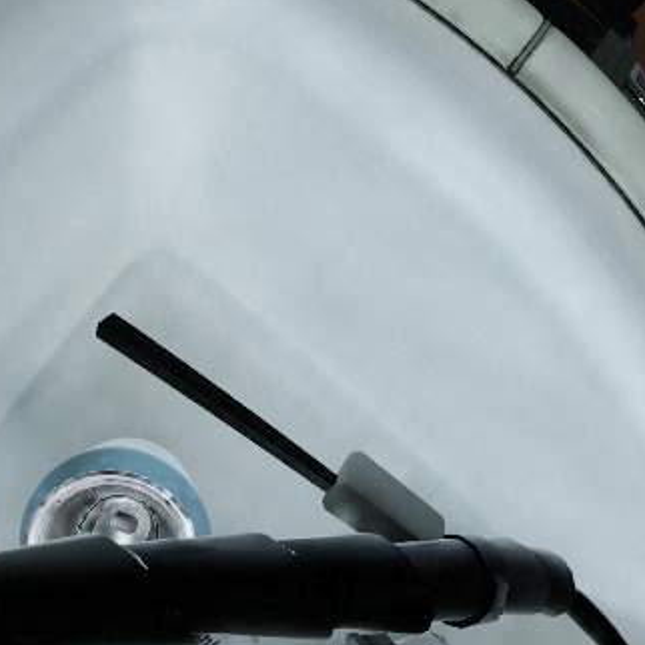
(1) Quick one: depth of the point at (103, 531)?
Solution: 13.7 centimetres
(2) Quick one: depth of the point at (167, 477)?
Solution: 15.3 centimetres
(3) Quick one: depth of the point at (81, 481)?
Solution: 13.8 centimetres
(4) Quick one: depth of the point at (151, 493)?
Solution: 14.6 centimetres
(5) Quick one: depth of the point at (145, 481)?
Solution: 14.1 centimetres
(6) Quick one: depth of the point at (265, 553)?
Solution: 3.8 centimetres
